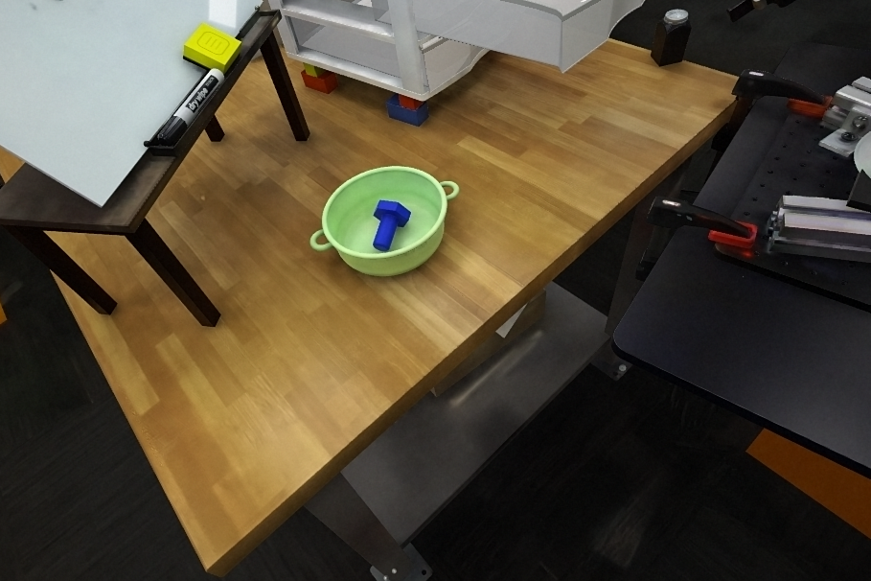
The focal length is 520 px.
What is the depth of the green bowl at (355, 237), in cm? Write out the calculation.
Real size ≈ 15.5 cm
Edge pixels: (329, 198), (441, 239)
Apparent size = √((441 - 329)² + (239 - 198)²) = 119 px
Distance from the camera = focal length · real size / apparent size = 520 · 15.5 / 119 = 67.7 cm
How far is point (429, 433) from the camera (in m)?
1.130
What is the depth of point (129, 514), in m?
1.277
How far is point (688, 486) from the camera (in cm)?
107.6
